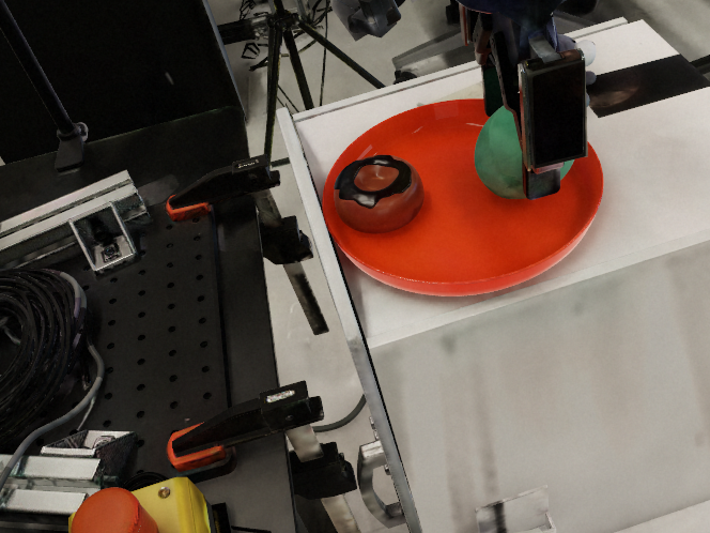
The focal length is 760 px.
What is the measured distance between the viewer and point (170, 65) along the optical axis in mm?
1944

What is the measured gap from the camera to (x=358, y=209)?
0.49 m

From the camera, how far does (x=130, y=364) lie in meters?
0.60

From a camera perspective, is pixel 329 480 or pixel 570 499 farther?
pixel 570 499

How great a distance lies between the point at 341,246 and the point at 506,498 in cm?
27.5

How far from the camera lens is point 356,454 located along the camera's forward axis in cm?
133.3

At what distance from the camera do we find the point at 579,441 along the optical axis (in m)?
0.58

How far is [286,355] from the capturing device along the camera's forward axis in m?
1.52

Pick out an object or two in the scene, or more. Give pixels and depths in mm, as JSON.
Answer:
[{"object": "brown toy doughnut", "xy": [398, 185], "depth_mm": 489}]

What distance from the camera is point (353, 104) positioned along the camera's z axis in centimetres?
61.6

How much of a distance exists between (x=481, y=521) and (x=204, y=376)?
257 mm

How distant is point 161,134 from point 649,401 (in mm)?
570

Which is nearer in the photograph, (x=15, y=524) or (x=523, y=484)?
(x=15, y=524)

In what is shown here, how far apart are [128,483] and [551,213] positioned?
335 mm

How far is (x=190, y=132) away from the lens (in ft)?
2.74

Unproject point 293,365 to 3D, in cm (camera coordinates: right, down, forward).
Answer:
(-12.0, 19.5, 149.7)

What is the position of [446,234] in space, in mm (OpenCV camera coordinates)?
(59, -20, 490)

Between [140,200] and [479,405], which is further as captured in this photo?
[140,200]
